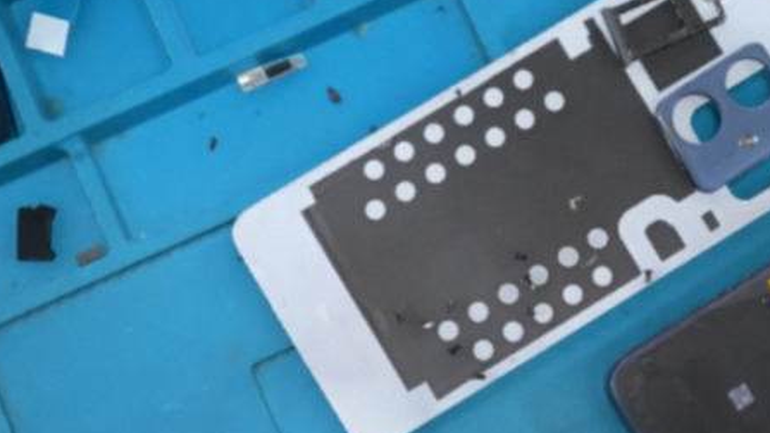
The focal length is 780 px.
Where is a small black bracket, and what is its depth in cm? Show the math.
Position in the image: (33, 221)
Opposite edges: (37, 207), (37, 261)
Apparent size = 261 − 207 = 54 px
Physical size ≈ 1.4 cm
Distance = focal length × physical size / apparent size = 780 × 1.4 / 54 = 20.2 cm
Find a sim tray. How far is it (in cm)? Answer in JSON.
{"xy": [617, 35], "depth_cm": 20.7}
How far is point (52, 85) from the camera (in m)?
0.212
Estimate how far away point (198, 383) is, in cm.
20.5
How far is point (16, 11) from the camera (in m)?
0.214
